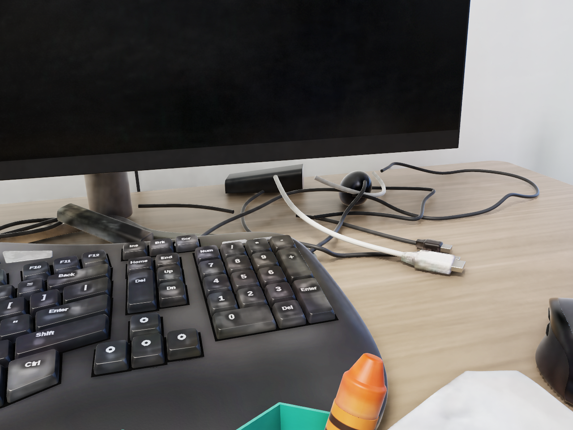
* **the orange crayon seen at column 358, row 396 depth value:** 5.8 inches
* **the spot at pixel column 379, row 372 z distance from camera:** 5.9 inches
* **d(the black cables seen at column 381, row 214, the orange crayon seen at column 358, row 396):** 17.2 inches
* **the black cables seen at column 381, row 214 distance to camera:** 22.5 inches
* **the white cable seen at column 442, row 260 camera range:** 17.4 inches
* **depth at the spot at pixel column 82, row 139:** 16.5 inches
